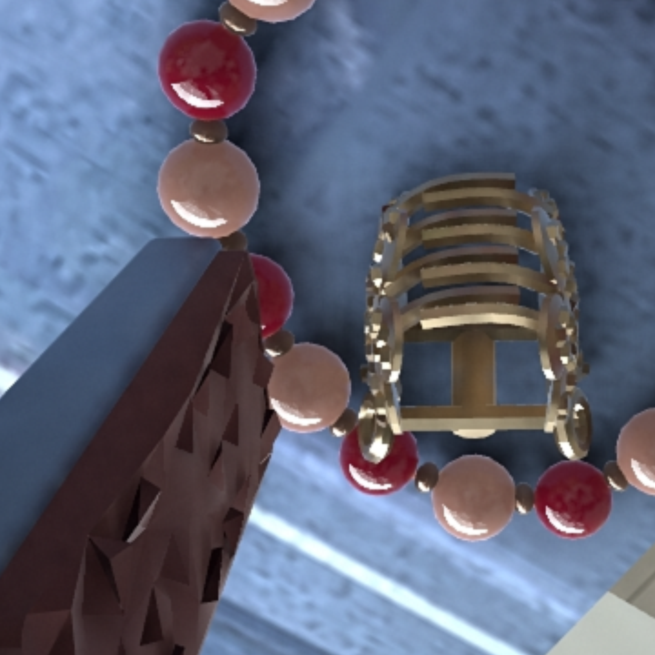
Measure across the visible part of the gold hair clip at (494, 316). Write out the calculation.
Physical size ≈ 1.6 cm
Endpoints: (364, 319), (578, 315)
Size in pixels = √((578 - 364)² + (319 - 315)²) = 214 px
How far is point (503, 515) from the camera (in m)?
0.094
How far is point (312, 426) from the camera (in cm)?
8.9
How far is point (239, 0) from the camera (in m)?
0.073
